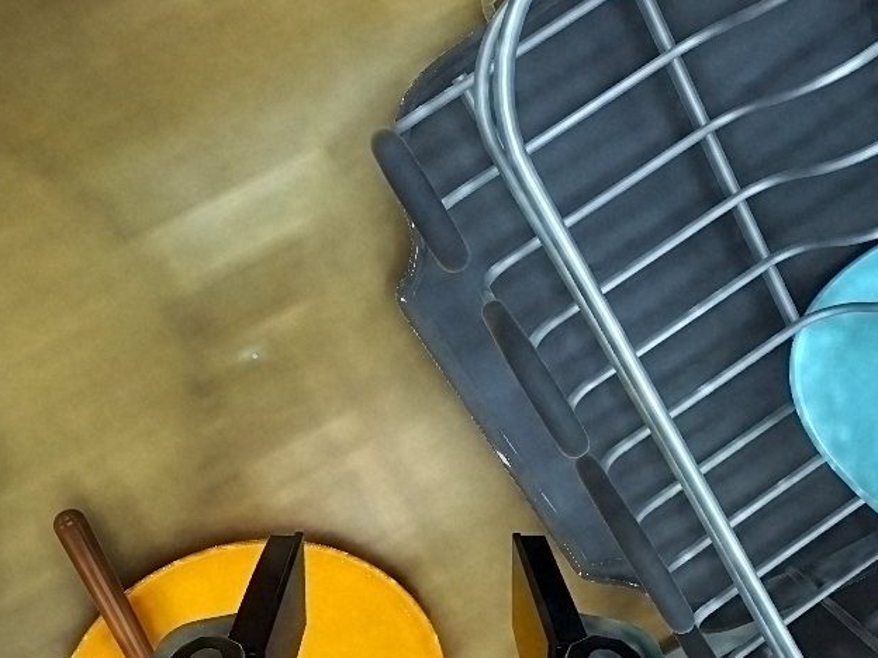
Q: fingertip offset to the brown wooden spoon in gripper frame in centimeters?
The gripper-frame move from the fingertips to the brown wooden spoon is 11.9 cm left, 9.5 cm down and 12.2 cm forward.

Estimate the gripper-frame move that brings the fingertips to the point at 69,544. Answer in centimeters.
Using the gripper's own axes, the move from the fingertips to the point at 69,544 is 13.7 cm left, 5.4 cm down and 11.5 cm forward.

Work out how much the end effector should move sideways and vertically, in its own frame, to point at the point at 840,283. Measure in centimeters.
In the end effector's frame, pointing the fingers straight at the point at 840,283 calls for a shift of 18.4 cm right and 5.0 cm up.

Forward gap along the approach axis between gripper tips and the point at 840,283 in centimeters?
Measured along the approach axis, the fingertips are short of the point at 840,283 by 14.2 cm.

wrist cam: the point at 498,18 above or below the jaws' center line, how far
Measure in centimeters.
In the eye-in-hand camera, the up/down gap between the gripper's aim and the point at 498,18 is 13.3 cm up.

